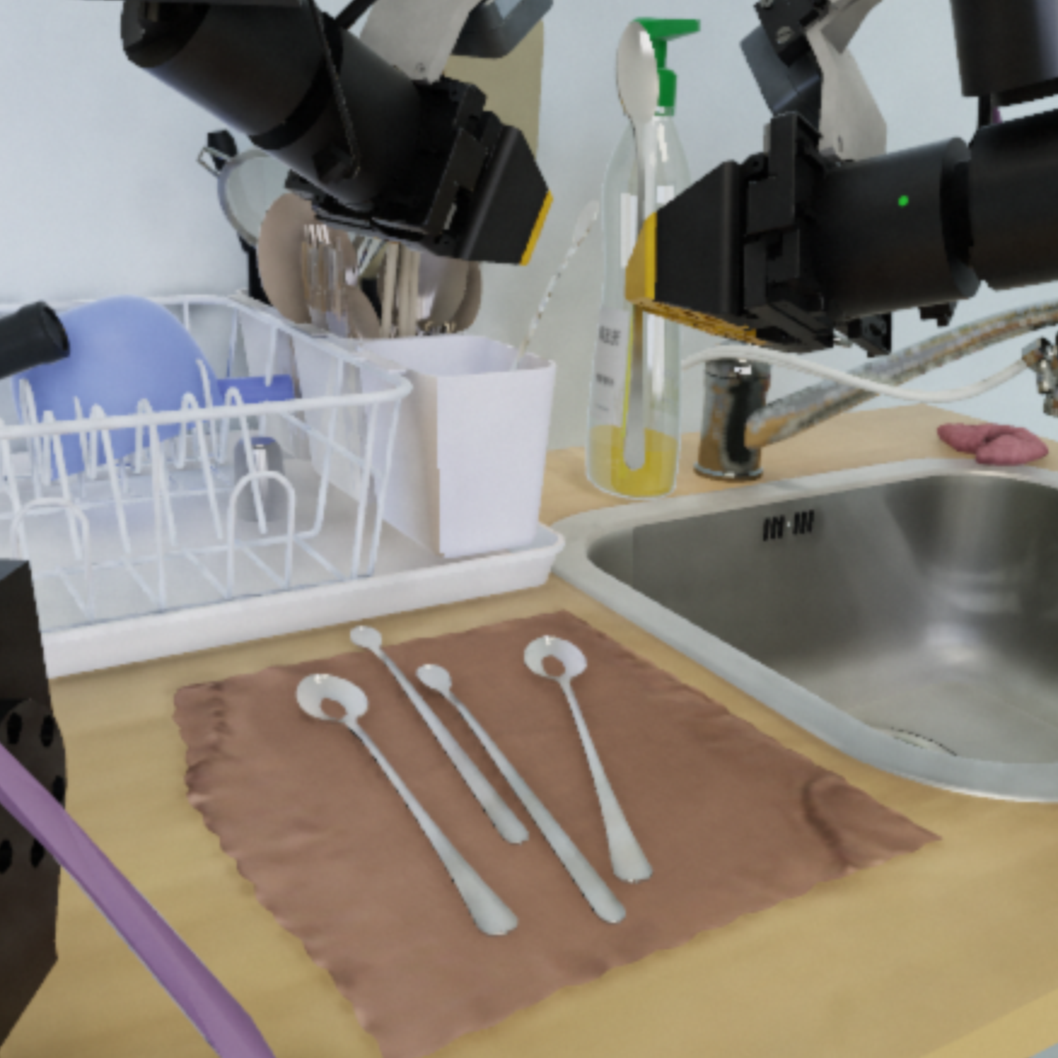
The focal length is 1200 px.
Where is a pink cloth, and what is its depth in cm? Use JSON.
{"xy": [993, 450], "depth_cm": 90.4}
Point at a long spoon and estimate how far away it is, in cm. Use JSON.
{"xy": [641, 54], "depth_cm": 53.0}
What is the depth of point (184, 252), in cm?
77.4
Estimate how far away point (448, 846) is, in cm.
41.5
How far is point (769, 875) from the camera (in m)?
0.413
